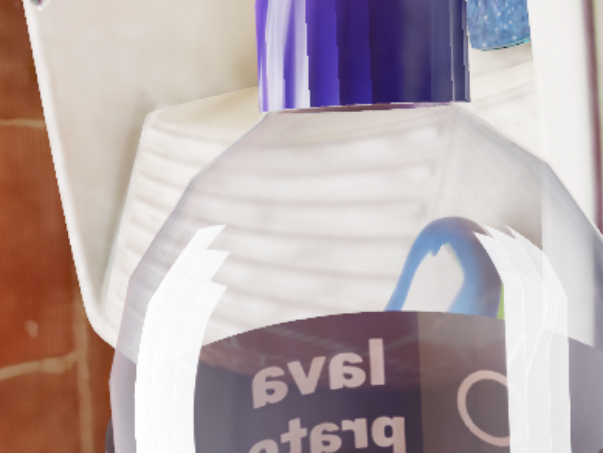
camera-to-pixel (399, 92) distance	6.0 centimeters
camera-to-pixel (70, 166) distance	62.4 centimeters
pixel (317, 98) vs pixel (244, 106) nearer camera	pixel (317, 98)
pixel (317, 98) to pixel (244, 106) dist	59.7 centimeters
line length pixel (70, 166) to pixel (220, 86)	17.8 centimeters
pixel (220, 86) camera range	69.4 centimeters
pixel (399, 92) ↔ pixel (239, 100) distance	62.0 centimeters
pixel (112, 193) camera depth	64.4 centimeters
